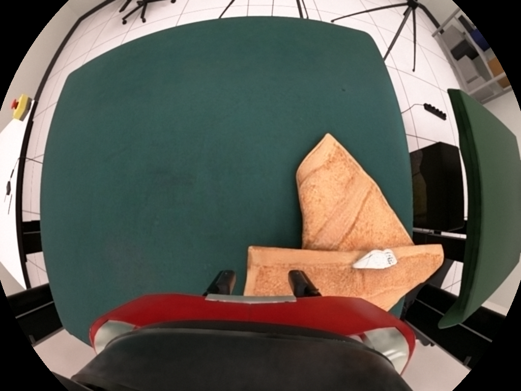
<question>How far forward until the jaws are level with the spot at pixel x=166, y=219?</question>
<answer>About 7.7 cm</answer>
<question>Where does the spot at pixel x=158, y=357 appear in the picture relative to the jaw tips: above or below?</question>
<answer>Below</answer>
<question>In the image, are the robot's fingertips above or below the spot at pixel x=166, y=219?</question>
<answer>Below</answer>
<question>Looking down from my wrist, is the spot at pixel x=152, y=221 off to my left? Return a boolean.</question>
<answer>True</answer>
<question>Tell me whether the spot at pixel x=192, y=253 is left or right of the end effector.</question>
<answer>Left</answer>
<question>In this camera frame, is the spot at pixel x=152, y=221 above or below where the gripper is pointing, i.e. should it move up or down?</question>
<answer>Up</answer>
